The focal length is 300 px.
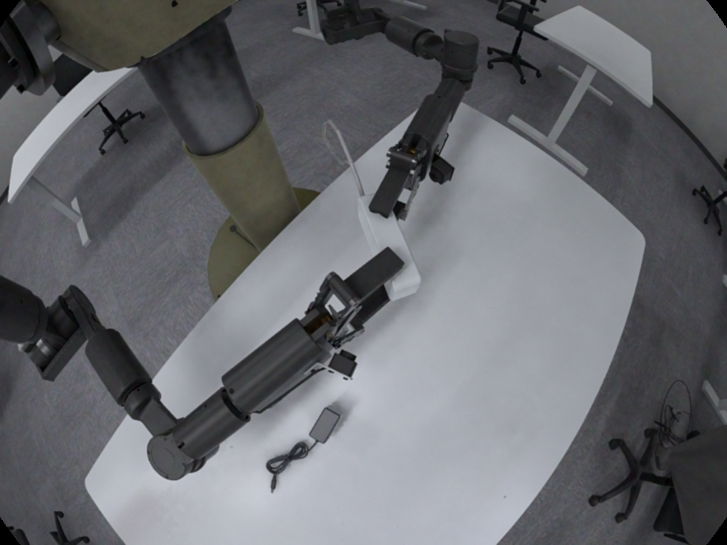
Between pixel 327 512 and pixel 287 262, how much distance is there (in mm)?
487

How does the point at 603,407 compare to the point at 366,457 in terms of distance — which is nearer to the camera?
the point at 366,457

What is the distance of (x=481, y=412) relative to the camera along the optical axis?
0.475 meters

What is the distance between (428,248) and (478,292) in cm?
13.2

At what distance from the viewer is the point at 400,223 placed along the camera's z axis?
0.612 meters

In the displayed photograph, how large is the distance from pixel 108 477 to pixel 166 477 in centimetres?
49.2

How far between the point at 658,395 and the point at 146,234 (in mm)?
3201

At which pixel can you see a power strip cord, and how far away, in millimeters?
(358,184), 352 millimeters

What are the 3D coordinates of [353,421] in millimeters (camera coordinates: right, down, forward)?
(-18, 259, 480)

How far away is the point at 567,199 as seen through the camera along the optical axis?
62.9cm

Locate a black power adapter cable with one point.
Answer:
[293, 450]

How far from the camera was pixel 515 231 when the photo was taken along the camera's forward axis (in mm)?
599

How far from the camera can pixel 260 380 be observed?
0.242 m

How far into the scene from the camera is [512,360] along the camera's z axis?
0.505m

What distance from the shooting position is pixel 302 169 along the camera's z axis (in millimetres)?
1593

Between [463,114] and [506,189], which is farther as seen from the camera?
[463,114]

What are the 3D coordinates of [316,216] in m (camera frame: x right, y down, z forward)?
(-0.100, -0.119, 0.624)

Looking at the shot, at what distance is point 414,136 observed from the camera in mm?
342
